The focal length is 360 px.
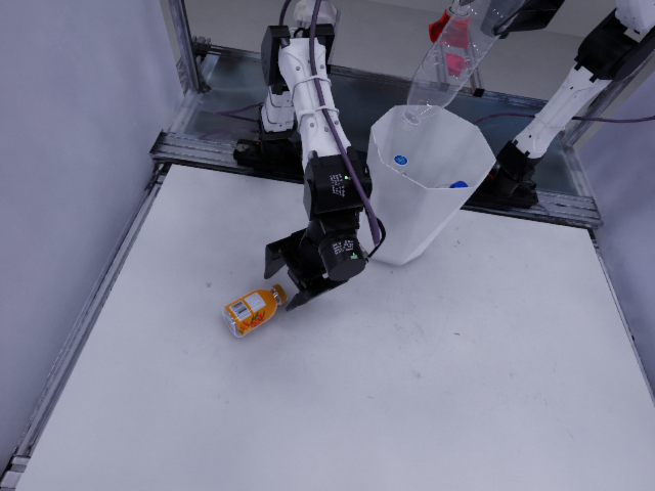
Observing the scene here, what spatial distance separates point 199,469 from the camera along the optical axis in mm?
573

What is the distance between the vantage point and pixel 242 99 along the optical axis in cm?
108.4

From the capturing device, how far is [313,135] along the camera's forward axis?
1.537ft

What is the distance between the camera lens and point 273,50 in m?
0.508

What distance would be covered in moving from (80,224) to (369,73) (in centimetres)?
99.5

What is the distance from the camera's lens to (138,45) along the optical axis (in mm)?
811

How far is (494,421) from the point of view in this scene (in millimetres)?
664

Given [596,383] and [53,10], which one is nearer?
[53,10]

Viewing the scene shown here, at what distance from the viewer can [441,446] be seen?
24.87 inches

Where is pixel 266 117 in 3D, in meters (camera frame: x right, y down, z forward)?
(-0.130, -0.273, 0.767)

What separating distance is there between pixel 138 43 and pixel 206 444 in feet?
2.764

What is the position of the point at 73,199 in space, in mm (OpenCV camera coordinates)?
(-469, -84, 664)

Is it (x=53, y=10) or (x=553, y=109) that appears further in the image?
(x=553, y=109)

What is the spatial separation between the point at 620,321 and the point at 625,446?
10.69 inches

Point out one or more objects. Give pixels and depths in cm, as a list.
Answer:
- clear plastic bottle (461, 37): 42.8 cm
- orange plastic bottle (264, 306): 67.3 cm

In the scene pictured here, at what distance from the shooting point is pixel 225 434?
60.3 cm

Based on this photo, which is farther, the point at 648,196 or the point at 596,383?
the point at 648,196

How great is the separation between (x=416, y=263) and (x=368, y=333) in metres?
0.212
